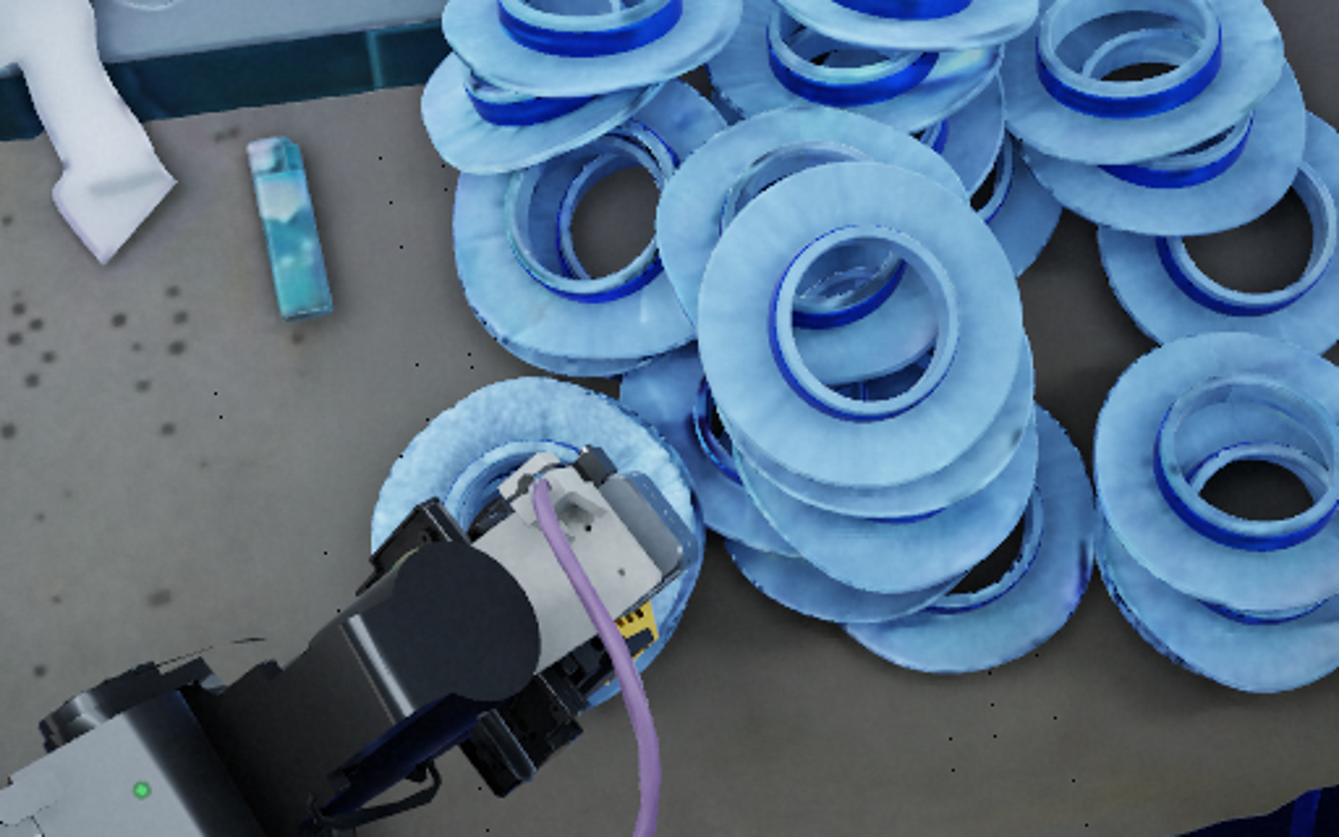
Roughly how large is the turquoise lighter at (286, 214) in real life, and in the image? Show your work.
True size ≈ 8.5 cm
Opposite edges: (271, 138), (308, 318)
Size in pixels = sqrt((308 - 271)^2 + (318 - 138)^2) = 184 px
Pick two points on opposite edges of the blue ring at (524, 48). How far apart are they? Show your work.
True size ≈ 11.5 cm
Opposite edges: (453, 48), (721, 48)
Size in pixels = 721 - 453 = 268 px
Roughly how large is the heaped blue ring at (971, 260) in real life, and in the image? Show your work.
True size ≈ 13.4 cm
Opposite edges: (744, 209), (976, 442)
Size in pixels = sqrt((976 - 744)^2 + (442 - 209)^2) = 329 px
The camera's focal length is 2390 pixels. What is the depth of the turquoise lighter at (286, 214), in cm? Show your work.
Depth = focal length * true size / size in pixels = 2390 * 8.5 / 184 = 110.4 cm
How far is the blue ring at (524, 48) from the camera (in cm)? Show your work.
Depth = focal length * true size / size in pixels = 2390 * 11.5 / 268 = 102.6 cm
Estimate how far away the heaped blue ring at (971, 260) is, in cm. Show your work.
Depth = focal length * true size / size in pixels = 2390 * 13.4 / 329 = 97.3 cm
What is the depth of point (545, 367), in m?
1.060
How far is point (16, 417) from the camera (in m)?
1.067
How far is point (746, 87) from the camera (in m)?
1.061
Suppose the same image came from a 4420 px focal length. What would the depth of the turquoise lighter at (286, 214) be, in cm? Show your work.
Depth = focal length * true size / size in pixels = 4420 * 8.5 / 184 = 204.2 cm
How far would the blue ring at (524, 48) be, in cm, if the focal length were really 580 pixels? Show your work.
Depth = focal length * true size / size in pixels = 580 * 11.5 / 268 = 24.9 cm
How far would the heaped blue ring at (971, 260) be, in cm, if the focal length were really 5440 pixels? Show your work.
Depth = focal length * true size / size in pixels = 5440 * 13.4 / 329 = 221.6 cm
